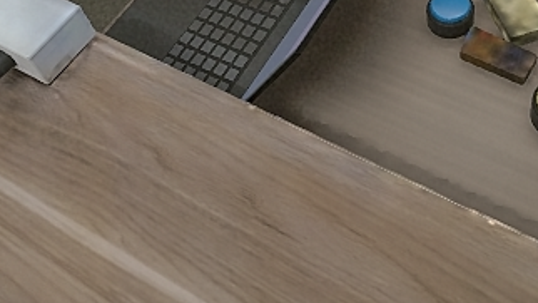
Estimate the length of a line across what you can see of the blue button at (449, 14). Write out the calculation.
True size ≈ 5.7 cm
Opposite edges: (426, 14), (474, 14)
Apparent size = 474 − 426 = 48 px
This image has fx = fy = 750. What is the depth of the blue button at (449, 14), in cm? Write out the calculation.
Distance from the camera = focal length × true size ÷ apparent size = 750 × 5.7 ÷ 48 = 89.1 cm
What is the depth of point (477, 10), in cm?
92.0
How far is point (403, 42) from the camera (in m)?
0.91
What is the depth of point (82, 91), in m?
0.72
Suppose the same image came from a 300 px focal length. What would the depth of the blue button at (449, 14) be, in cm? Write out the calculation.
Distance from the camera = focal length × true size ÷ apparent size = 300 × 5.7 ÷ 48 = 35.6 cm
